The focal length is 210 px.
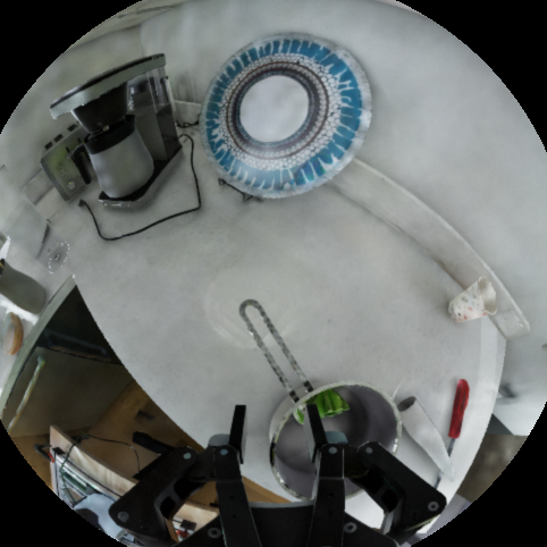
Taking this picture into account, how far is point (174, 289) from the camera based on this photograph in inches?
14.02

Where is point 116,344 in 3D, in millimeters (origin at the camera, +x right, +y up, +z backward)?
(-290, -130, -296)

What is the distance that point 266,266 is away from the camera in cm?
39.4

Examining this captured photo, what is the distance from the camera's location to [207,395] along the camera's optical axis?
0.282 meters

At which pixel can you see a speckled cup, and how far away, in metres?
(478, 306), 0.289 metres

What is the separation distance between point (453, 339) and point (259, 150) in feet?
2.093

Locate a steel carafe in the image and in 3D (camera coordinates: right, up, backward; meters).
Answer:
[123, 161], at (-0.332, 0.251, -0.336)

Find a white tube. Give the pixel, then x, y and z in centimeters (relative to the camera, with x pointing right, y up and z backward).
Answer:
(420, 427), at (26.0, -26.7, -23.3)

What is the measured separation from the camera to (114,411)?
86.8 cm

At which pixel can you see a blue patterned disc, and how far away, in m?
(266, 93), 0.351 m

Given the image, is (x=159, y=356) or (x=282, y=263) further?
(x=282, y=263)

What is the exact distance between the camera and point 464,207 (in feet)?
1.038

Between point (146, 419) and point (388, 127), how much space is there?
5.484ft

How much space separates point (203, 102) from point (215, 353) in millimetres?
602

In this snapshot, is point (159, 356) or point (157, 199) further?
point (157, 199)

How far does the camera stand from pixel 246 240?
16.43 inches

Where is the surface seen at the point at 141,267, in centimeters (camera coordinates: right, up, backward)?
(-27.0, 1.4, -37.0)

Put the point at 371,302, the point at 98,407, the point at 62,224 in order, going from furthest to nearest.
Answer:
the point at 98,407 → the point at 62,224 → the point at 371,302

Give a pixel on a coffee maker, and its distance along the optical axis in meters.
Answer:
[144,92], 0.289 meters

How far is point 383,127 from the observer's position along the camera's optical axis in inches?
13.08

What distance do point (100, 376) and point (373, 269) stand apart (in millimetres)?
1098

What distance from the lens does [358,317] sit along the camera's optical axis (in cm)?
36.3
